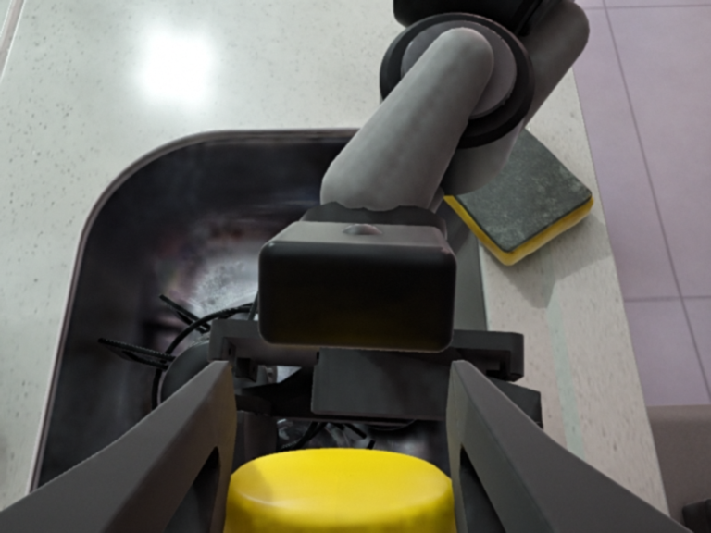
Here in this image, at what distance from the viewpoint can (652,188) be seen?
144.7 cm

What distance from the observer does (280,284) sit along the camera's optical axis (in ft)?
0.446

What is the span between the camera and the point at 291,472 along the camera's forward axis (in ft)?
0.370

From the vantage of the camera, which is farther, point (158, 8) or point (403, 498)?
point (158, 8)

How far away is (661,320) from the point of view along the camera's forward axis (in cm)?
130.6

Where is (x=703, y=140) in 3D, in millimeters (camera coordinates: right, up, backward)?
(798, 290, -1504)

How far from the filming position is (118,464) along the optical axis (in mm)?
74

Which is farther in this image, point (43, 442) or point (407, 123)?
point (43, 442)

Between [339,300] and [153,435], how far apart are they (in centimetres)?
6.0

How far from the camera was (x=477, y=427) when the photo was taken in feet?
0.296

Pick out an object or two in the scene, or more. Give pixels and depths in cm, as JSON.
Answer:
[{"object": "stove grate", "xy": [128, 350], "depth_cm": 48.7}]

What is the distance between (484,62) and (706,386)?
123.2 cm

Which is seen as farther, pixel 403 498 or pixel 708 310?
pixel 708 310

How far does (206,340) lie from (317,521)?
382mm

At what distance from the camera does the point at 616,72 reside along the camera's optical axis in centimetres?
159.7

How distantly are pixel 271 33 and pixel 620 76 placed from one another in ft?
4.204

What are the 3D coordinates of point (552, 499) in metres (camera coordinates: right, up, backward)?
(0.020, -0.024, -0.066)

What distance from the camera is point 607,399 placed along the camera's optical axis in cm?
41.0
